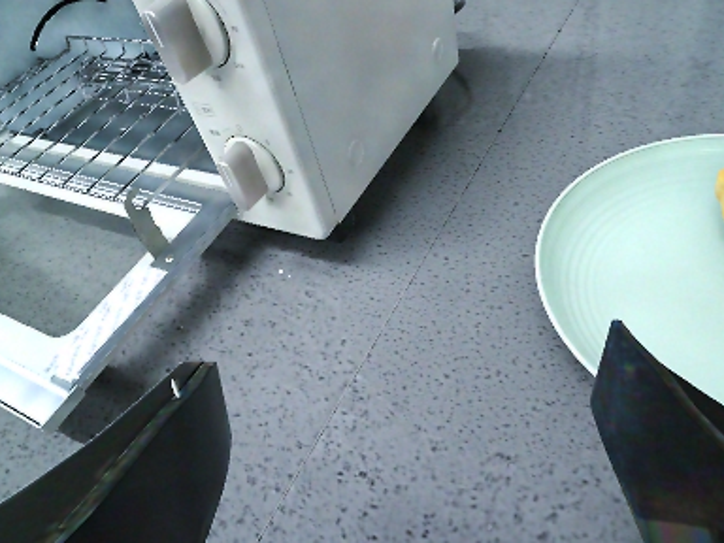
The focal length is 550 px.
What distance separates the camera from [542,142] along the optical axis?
37.5 centimetres

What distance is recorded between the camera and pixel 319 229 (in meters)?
0.306

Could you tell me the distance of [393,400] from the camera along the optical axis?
26.6cm

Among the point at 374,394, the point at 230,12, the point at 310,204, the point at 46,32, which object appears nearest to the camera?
the point at 230,12

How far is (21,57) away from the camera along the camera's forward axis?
46.2 cm

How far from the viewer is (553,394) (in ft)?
0.820

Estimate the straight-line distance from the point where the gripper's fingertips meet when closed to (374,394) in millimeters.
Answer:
158

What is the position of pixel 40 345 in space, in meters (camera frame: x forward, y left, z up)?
(0.296, 0.171, -0.040)

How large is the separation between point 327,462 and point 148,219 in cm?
16.5

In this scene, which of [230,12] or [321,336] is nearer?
[230,12]

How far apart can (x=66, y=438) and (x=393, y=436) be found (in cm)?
17.7

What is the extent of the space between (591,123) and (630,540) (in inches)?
10.83

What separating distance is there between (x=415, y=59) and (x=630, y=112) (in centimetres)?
15.7

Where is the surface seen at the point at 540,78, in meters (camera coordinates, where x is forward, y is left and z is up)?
(0.429, -0.141, 0.153)

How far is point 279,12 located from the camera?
0.771 ft

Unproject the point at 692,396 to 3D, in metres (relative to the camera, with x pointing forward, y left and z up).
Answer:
(0.088, -0.054, -0.021)

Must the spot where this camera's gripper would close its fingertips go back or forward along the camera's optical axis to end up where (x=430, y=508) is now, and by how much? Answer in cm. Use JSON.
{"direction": "forward", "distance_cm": 11.1}

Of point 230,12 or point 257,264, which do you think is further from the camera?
point 257,264

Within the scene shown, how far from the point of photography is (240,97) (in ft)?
0.842

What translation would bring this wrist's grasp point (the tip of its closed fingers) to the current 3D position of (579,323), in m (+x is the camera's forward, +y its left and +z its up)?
(0.144, -0.096, -0.002)

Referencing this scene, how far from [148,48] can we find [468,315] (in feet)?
1.504

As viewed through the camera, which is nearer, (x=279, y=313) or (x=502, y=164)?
(x=279, y=313)

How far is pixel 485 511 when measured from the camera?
0.223m

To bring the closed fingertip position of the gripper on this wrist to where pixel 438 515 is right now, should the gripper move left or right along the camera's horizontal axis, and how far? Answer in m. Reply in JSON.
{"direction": "right", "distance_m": 0.022}

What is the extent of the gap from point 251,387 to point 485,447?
12.5cm

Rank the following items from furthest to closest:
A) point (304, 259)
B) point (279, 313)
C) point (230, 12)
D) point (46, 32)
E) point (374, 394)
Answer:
point (46, 32) → point (304, 259) → point (279, 313) → point (374, 394) → point (230, 12)

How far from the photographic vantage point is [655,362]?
0.092 m
